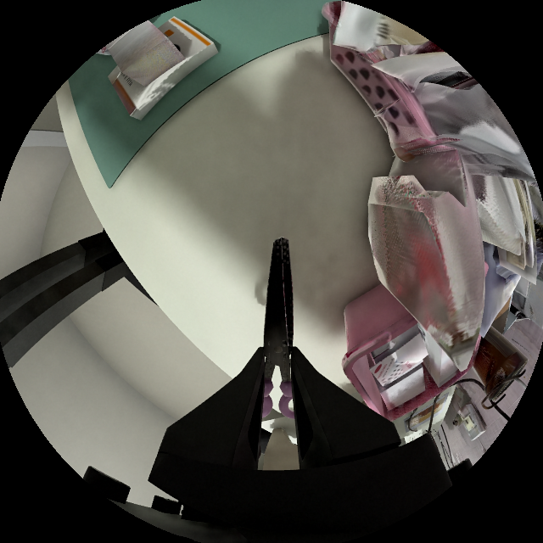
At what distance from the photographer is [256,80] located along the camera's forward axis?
114 mm

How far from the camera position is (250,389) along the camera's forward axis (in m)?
0.058

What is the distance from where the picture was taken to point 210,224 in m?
0.169

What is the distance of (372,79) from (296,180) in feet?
0.375

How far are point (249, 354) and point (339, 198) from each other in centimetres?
20.3

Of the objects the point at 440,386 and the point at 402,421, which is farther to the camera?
the point at 402,421

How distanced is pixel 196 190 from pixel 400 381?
11.16 inches

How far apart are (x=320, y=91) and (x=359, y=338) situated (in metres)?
0.217

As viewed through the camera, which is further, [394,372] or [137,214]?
[137,214]

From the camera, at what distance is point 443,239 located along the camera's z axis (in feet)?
0.232

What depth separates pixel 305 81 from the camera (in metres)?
0.113

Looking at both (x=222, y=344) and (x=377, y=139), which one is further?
(x=222, y=344)

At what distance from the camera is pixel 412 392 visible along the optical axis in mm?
164

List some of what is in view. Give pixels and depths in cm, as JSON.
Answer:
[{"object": "printed card", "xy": [395, 361], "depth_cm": 13.2}, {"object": "white product box", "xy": [138, 101], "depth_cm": 10.0}, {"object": "packet", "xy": [408, 225], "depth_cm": 10.3}]

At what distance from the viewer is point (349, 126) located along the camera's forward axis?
0.422 ft

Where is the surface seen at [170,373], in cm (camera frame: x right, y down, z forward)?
(-91.2, 91.9, 140.3)

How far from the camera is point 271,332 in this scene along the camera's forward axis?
0.311 ft

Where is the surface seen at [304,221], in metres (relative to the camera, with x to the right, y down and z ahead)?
(0.029, -0.044, 0.164)
